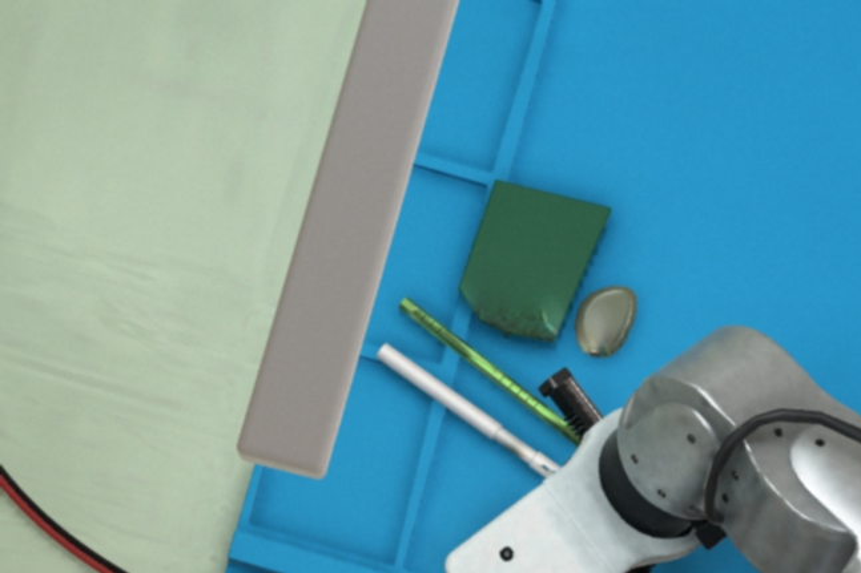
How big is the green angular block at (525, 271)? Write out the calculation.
Actual size ≈ 7.5 cm
Edges: (503, 337), (553, 193)
Apparent size = √((553 − 503)² + (337 − 193)²) = 152 px
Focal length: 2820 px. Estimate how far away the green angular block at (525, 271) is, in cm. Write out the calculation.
Distance from the camera = focal length × actual size / apparent size = 2820 × 7.5 / 152 = 139.1 cm
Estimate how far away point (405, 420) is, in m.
1.325
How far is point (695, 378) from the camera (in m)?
1.060
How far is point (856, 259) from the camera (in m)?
1.350
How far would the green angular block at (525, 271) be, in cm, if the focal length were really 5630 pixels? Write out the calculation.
Distance from the camera = focal length × actual size / apparent size = 5630 × 7.5 / 152 = 277.8 cm
